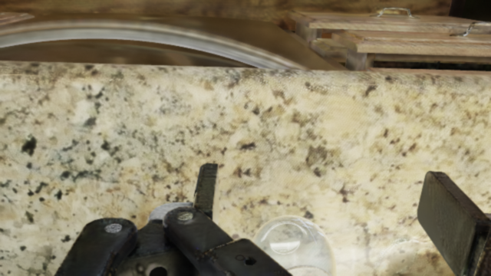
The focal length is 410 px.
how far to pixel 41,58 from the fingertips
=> 433 mm, roughly.
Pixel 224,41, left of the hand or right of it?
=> Looks like left.
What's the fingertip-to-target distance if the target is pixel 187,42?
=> Looks like 336 mm.
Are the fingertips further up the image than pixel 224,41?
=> No.
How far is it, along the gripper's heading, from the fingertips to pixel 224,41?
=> Looks like 325 mm.
